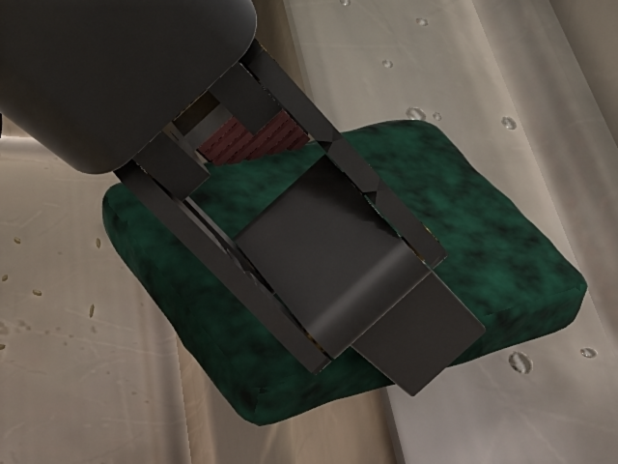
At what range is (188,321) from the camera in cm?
37.5

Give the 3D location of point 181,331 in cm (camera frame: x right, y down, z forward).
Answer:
(-2.9, 2.2, 38.0)

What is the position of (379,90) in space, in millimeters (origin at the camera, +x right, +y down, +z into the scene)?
(24, -48, 576)

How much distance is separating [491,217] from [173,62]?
0.557 ft

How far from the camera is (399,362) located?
37.1 centimetres

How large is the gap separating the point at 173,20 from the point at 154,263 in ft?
0.437

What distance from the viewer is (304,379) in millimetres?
364

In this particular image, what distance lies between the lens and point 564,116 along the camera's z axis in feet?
1.869

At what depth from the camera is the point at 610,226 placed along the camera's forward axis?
1.728 ft

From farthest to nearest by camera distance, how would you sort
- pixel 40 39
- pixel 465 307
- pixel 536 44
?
1. pixel 536 44
2. pixel 465 307
3. pixel 40 39

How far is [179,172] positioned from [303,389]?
93mm

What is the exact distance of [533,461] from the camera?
45.1 cm

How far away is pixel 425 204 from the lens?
418 millimetres

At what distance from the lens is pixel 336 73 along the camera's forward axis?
1.897 ft

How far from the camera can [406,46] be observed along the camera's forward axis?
1.971 feet

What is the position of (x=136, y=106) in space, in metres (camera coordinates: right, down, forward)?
(-0.027, -0.020, 0.267)

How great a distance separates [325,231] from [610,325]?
21.1 centimetres

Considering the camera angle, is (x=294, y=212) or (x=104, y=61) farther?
(x=294, y=212)

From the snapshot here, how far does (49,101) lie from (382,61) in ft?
1.123

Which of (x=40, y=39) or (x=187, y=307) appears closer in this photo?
(x=40, y=39)

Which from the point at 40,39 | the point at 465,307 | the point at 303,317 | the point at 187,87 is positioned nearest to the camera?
the point at 40,39

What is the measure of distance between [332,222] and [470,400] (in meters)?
0.166

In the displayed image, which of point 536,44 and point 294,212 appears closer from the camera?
point 294,212
